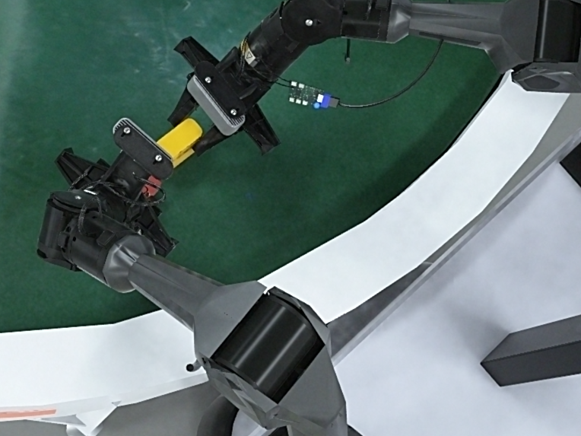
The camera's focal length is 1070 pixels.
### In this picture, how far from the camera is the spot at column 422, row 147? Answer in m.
about 1.39 metres

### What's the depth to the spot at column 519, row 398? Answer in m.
about 1.37 metres

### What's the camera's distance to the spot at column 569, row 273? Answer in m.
about 1.42 metres

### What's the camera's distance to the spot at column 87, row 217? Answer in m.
about 1.01 metres

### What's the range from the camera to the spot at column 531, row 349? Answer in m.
about 1.24 metres

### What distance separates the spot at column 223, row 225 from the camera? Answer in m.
about 1.30 metres

